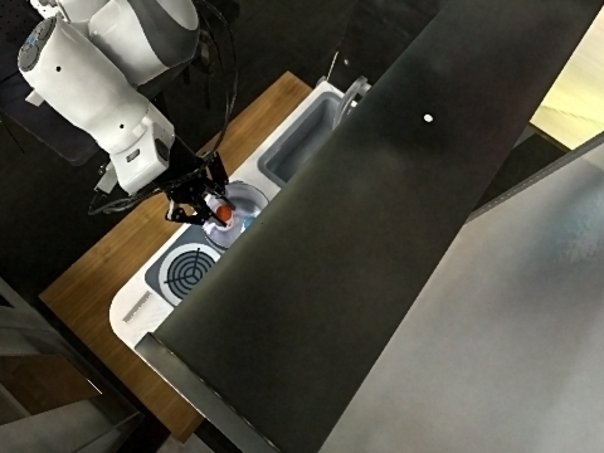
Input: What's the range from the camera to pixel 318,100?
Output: Its depth is about 78.9 cm.
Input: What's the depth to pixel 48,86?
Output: The camera is 36.3 cm from pixel 48,86.
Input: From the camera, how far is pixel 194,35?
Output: Maybe 43.5 cm.
